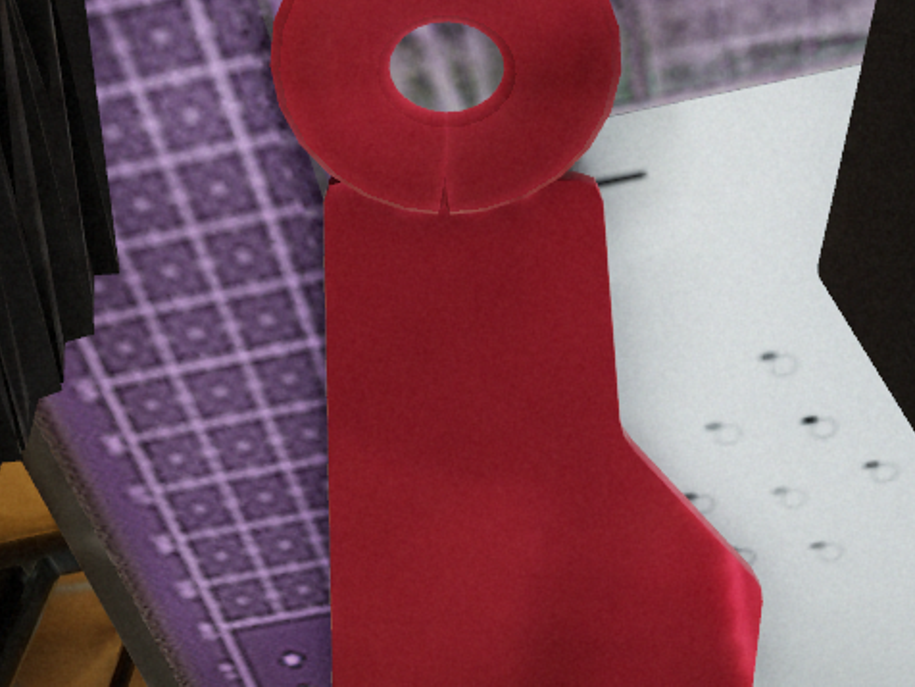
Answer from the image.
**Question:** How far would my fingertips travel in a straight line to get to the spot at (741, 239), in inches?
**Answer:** About 2.3 in

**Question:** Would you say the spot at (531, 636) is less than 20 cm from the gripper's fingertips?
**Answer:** Yes

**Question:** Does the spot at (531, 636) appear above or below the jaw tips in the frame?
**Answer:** Below

